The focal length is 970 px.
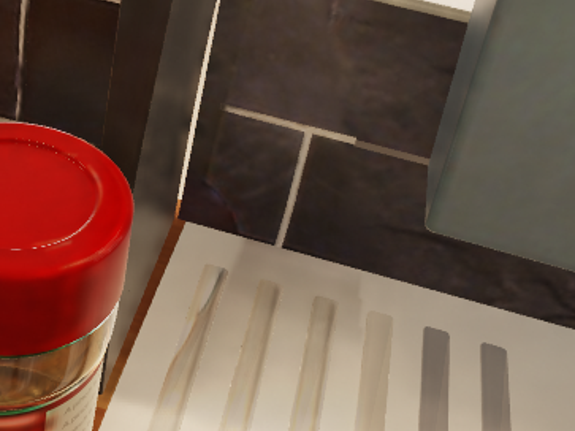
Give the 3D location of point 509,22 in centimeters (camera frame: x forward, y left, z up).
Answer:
(22.4, -4.9, 4.3)

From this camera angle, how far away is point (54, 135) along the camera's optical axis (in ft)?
0.605

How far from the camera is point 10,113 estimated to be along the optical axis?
270 millimetres

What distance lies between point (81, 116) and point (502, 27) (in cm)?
11.5

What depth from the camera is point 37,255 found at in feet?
0.520

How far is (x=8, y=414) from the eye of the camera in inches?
6.95

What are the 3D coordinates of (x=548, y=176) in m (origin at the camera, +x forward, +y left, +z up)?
(0.252, -0.064, 0.010)

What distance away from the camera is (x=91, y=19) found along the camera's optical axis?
24.8 cm

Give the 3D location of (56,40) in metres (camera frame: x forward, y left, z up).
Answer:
(0.253, 0.062, 0.047)

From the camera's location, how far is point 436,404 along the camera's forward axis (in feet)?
0.956

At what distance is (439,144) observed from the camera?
0.278 meters

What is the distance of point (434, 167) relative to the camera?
278 mm

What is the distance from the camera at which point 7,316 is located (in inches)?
6.25
